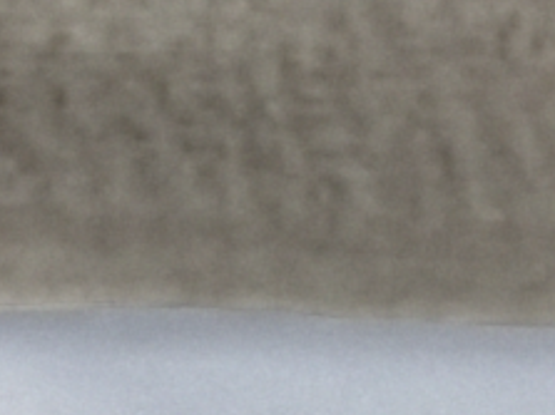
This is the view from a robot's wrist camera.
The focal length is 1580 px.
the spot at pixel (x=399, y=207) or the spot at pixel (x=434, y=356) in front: The spot at pixel (x=399, y=207)
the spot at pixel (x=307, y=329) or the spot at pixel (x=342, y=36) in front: The spot at pixel (x=342, y=36)
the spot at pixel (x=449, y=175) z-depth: 21 centimeters
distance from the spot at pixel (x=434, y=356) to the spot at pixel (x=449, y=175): 5 centimeters
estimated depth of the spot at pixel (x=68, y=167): 22 centimeters
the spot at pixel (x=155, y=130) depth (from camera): 22 centimeters
